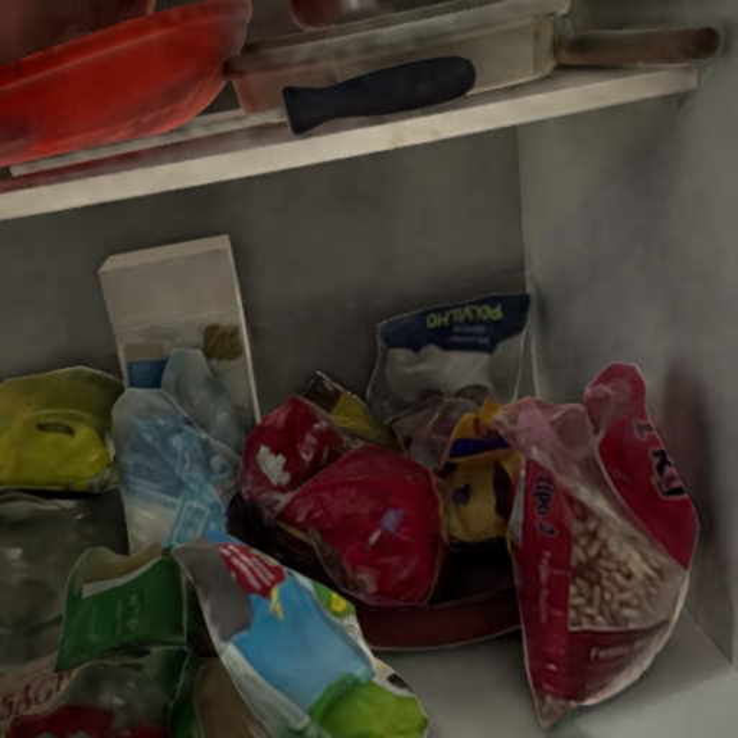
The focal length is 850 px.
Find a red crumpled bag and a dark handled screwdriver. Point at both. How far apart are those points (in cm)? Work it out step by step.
Red crumpled bag: pixel (374, 557), depth: about 60.6 cm
Dark handled screwdriver: pixel (410, 79), depth: about 45.0 cm
Offset across the image: about 28.7 cm
Depth offset = 60.6 - 45.0 = 15.6 cm
Total distance = sqrt(offset across the image^2 + depth offset^2) = sqrt(28.7^2 + 15.6^2) = 32.7 cm
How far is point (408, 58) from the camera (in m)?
0.481
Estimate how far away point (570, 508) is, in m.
0.511
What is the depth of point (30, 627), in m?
0.642
